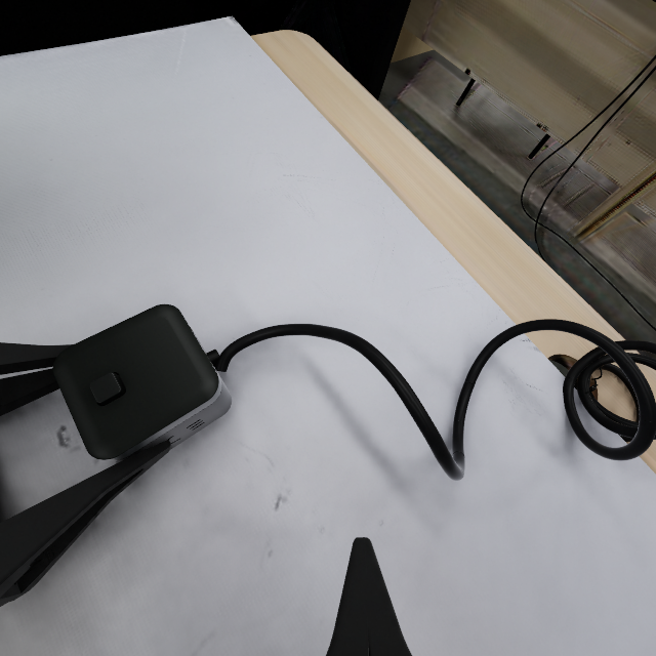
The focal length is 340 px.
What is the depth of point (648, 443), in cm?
18.5
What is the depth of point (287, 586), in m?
0.184
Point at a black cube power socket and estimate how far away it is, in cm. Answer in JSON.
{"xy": [174, 395], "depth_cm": 16.3}
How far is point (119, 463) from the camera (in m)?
0.156
